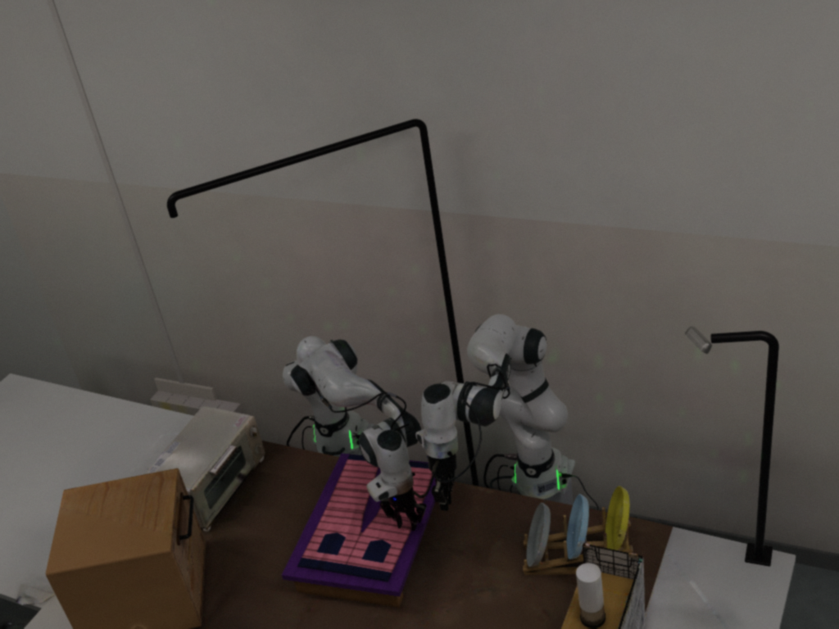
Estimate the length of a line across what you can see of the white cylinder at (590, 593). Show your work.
Physical size ≈ 13.0 cm
Edge pixels: (587, 562), (592, 612)
Size in the image = √((592 − 587)² + (612 − 562)²) = 50 px
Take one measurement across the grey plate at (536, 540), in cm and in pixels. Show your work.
Physical size ≈ 17.8 cm
Edge pixels: (532, 566), (544, 504)
Size in the image = √((544 − 532)² + (566 − 504)²) = 63 px
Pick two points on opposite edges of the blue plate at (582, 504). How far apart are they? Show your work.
Physical size ≈ 17.8 cm
Edge pixels: (573, 558), (582, 494)
Size in the image = √((582 − 573)² + (558 − 494)²) = 65 px
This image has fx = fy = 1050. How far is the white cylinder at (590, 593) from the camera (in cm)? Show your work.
Depth = focal length × physical size / size in the image = 1050 × 13.0 / 50 = 273.0 cm
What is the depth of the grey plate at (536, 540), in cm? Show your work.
Depth = focal length × physical size / size in the image = 1050 × 17.8 / 63 = 296.7 cm
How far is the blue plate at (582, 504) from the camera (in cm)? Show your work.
Depth = focal length × physical size / size in the image = 1050 × 17.8 / 65 = 287.5 cm
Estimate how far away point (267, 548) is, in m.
3.25
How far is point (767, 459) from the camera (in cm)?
273.9
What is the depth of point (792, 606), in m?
3.70
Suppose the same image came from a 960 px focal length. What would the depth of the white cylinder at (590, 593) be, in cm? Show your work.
Depth = focal length × physical size / size in the image = 960 × 13.0 / 50 = 249.6 cm
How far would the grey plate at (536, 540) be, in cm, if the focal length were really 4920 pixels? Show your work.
Depth = focal length × physical size / size in the image = 4920 × 17.8 / 63 = 1390.1 cm
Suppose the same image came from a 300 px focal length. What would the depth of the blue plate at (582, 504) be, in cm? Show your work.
Depth = focal length × physical size / size in the image = 300 × 17.8 / 65 = 82.2 cm
